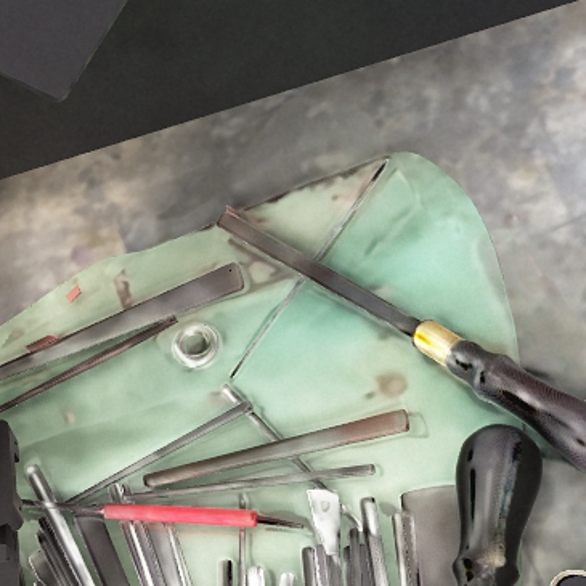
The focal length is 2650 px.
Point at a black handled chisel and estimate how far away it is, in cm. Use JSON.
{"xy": [496, 451], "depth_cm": 129.3}
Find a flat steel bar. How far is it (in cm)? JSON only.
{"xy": [199, 291], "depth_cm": 143.9}
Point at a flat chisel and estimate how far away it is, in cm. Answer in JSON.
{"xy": [485, 371], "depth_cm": 133.0}
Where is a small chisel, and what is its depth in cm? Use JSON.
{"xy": [201, 431], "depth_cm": 139.5}
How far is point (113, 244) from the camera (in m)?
1.481
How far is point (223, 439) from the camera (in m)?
1.392
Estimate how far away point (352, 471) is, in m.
1.351
